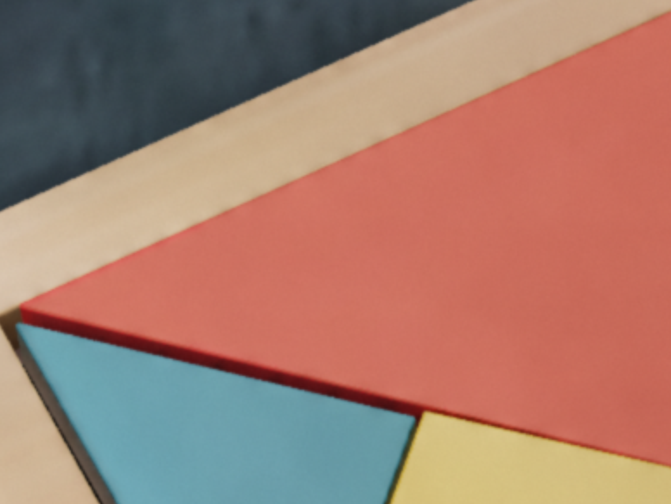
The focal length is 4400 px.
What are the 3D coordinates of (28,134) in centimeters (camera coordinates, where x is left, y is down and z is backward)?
(2.6, -1.0, -37.8)

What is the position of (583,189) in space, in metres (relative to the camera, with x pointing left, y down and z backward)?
(-0.020, -0.005, -0.362)

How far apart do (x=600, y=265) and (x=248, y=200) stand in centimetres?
3.0

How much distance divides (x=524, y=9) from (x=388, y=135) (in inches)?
0.67

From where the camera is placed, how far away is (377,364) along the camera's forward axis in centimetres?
35.4

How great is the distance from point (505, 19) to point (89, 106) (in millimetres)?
37

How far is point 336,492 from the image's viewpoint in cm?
34.8

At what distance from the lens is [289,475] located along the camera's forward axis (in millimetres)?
349

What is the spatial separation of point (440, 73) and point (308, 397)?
3.3 centimetres

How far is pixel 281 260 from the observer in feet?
1.179

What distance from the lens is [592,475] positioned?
34.8 centimetres

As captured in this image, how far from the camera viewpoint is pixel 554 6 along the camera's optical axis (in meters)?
0.372

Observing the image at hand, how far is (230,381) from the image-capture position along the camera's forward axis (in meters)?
0.354

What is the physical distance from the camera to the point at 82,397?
0.353 metres

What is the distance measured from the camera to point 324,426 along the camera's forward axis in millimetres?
351

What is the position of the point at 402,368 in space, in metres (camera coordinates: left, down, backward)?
(-0.005, 0.009, -0.354)
